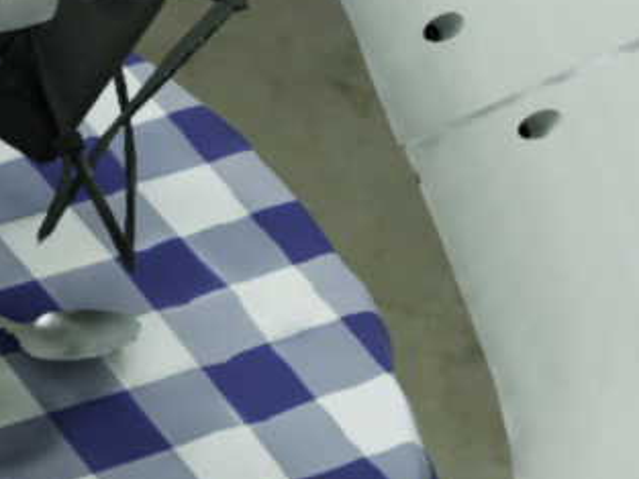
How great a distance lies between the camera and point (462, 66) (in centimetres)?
85.0

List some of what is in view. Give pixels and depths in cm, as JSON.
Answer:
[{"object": "spoon", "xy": [80, 339], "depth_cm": 155.5}]

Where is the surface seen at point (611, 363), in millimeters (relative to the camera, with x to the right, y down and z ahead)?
(74, 32, 844)

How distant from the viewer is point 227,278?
5.270ft

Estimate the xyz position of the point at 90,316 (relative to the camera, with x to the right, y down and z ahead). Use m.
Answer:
(-0.107, 0.036, 1.562)

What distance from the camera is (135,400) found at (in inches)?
60.37

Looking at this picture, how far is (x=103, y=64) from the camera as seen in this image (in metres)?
1.44

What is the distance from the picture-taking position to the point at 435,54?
85.4 centimetres

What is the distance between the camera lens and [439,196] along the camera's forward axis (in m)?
0.88

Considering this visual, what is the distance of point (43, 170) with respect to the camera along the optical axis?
1654 millimetres

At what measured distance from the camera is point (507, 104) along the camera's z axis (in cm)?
84.7
